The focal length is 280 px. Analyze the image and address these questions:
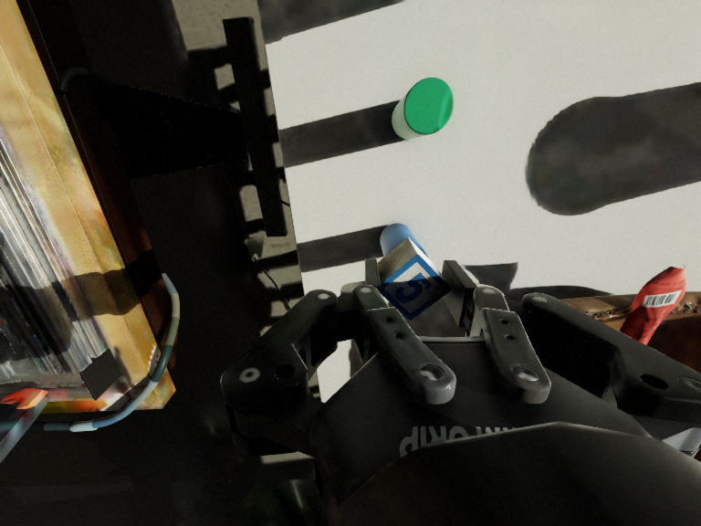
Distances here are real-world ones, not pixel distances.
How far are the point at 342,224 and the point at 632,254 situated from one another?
264mm

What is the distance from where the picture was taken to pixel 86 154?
269mm

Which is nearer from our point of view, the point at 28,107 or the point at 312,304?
the point at 312,304

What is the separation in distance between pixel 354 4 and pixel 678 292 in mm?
310

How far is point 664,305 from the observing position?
0.212 metres

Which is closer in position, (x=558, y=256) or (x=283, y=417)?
(x=283, y=417)

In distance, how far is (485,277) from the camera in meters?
0.267

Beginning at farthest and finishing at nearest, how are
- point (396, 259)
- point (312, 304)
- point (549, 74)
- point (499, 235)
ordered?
point (499, 235), point (549, 74), point (396, 259), point (312, 304)

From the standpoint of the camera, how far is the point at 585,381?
0.103m

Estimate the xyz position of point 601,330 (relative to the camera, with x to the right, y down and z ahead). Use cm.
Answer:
(8.8, 2.3, 9.9)

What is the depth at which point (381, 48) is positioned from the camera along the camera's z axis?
0.201 meters

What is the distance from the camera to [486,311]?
0.336 ft

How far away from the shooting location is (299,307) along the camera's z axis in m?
0.112

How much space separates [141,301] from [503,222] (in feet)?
1.301

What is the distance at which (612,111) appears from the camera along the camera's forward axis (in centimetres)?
21.3

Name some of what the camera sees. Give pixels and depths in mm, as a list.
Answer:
- red stick packet (653,302): 212 mm
- green cylinder (424,114): 163 mm

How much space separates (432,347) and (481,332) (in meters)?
0.023

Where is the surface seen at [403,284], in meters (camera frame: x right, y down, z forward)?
(0.029, 0.012, 0.154)
